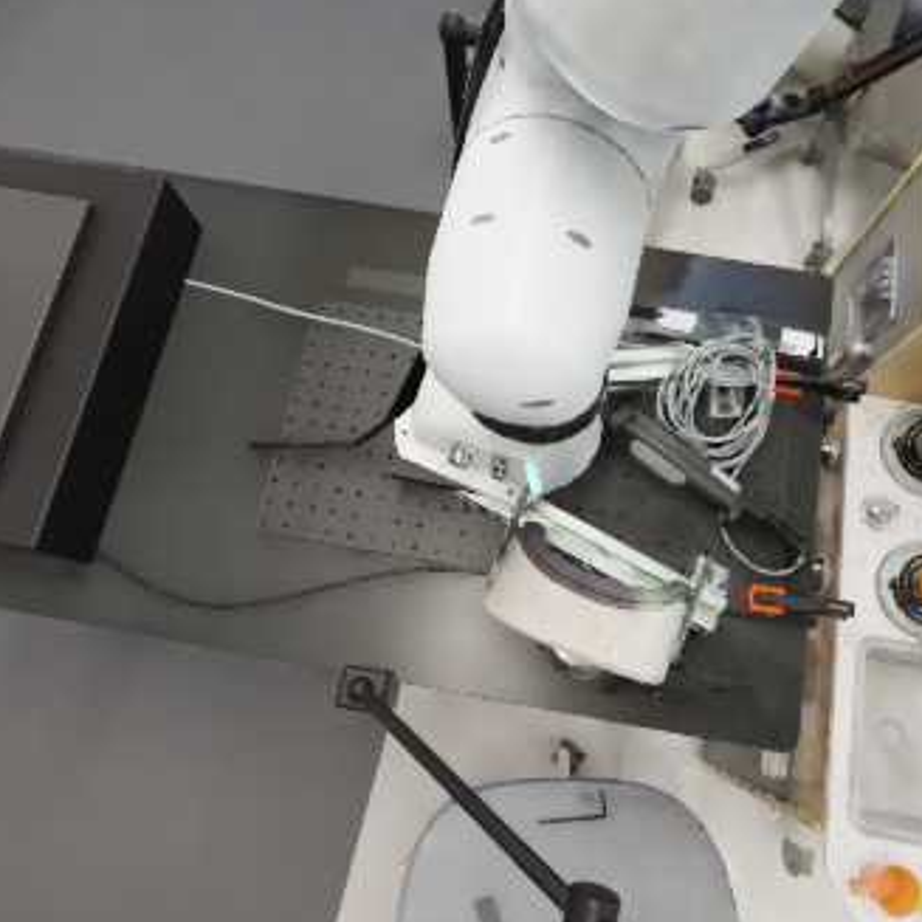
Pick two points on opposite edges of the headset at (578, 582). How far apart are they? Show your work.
Actual size ≈ 18.8 cm
Endpoints: (496, 550), (687, 626)
Apparent size = √((687 − 496)² + (626 − 550)²) = 206 px
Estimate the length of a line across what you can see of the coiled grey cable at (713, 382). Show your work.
Actual size ≈ 12.1 cm
Endpoints: (681, 358), (766, 422)
Apparent size = √((766 − 681)² + (422 − 358)²) = 106 px
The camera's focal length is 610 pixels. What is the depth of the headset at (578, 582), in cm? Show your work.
Distance = focal length × actual size / apparent size = 610 × 18.8 / 206 = 55.7 cm
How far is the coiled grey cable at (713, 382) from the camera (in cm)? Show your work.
Distance = focal length × actual size / apparent size = 610 × 12.1 / 106 = 69.6 cm
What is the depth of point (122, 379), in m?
0.689
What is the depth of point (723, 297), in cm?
77.5
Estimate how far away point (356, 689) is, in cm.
60.9
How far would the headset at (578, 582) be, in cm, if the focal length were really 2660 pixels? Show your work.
Distance = focal length × actual size / apparent size = 2660 × 18.8 / 206 = 242.8 cm
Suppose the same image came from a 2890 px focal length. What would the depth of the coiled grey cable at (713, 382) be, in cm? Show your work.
Distance = focal length × actual size / apparent size = 2890 × 12.1 / 106 = 329.9 cm
